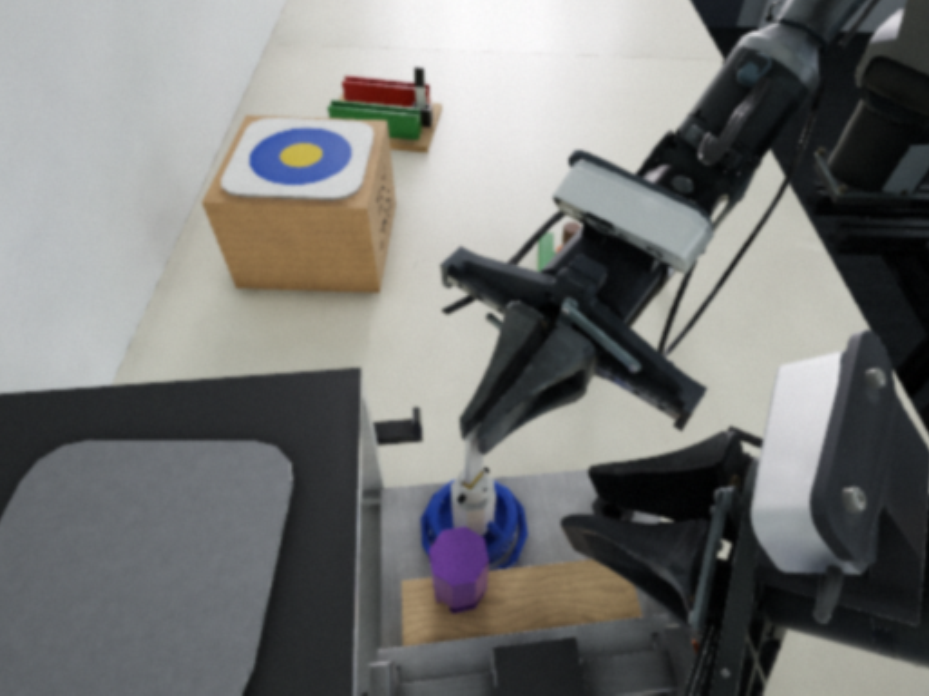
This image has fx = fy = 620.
### In the real world, how wide is the purple octagonal cylinder, in centimetres? Digits only.
2.7

### Which sits closer to the camera, the card at x=321, y=147 or the purple octagonal cylinder, in this frame?
purple octagonal cylinder

### From where this photo was taken, how far away is the card box, in centimetres? Digits only.
57.2

### Estimate, in the real 3D scene, the distance from the purple octagonal cylinder at x=457, y=577 to the card box at x=326, y=251. Give it in centimetres. Digits only.
36.9

